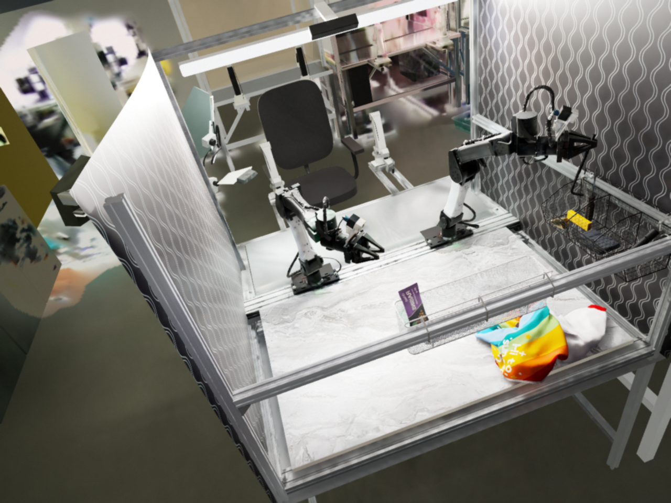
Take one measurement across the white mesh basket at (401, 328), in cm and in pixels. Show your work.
Physical span ~ 38.8 cm
Edges: (398, 330), (551, 275)
Span in the image = sqrt((551 - 398)**2 + (330 - 275)**2) = 163 px
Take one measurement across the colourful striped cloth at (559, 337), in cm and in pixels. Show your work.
Physical span ~ 38.3 cm
Edges: (495, 362), (607, 320)
Span in the image = sqrt((607 - 495)**2 + (362 - 320)**2) = 120 px
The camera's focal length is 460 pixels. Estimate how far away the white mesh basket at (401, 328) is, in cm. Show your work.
Depth = focal length * physical span / span in the image = 460 * 38.8 / 163 = 109.5 cm
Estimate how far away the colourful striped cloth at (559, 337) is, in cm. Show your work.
Depth = focal length * physical span / span in the image = 460 * 38.3 / 120 = 146.8 cm
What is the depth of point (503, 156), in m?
1.89
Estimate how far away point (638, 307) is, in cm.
143.4
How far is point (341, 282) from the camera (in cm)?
186.7
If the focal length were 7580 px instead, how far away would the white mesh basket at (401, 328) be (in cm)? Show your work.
Depth = focal length * physical span / span in the image = 7580 * 38.8 / 163 = 1804.3 cm
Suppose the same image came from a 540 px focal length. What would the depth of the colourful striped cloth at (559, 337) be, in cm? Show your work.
Depth = focal length * physical span / span in the image = 540 * 38.3 / 120 = 172.3 cm
